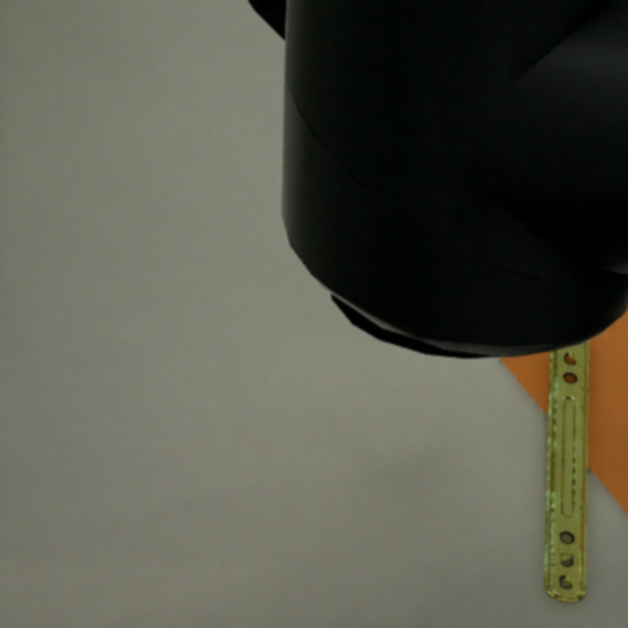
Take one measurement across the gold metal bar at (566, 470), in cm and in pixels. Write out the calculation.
True size ≈ 1.6 cm
Endpoints: (546, 470), (587, 471)
Size in pixels = √((587 − 546)² + (471 − 470)²) = 41 px
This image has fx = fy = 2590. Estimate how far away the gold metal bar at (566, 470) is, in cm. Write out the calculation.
Distance = focal length × true size / size in pixels = 2590 × 1.6 / 41 = 101.1 cm
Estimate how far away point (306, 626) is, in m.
0.94
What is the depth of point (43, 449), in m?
0.97
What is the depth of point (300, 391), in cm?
101.8
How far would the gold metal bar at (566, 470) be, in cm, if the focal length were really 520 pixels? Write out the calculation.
Distance = focal length × true size / size in pixels = 520 × 1.6 / 41 = 20.3 cm
